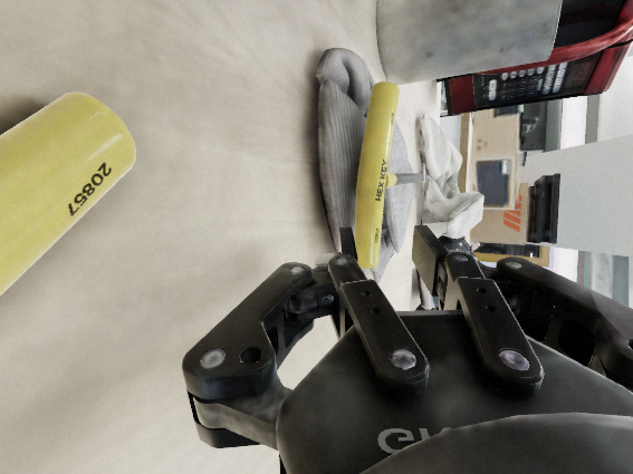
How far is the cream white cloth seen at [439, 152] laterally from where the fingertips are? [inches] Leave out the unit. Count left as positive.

-6

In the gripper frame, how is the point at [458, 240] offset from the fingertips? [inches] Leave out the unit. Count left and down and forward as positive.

(-8, 6, 14)

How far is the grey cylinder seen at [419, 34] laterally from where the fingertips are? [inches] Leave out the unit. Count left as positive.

-2

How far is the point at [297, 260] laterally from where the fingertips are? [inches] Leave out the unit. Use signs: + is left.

2

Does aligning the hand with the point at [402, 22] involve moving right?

yes

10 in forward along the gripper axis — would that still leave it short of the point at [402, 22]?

no

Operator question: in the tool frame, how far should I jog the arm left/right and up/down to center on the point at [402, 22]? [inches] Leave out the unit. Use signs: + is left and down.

(-2, -6)

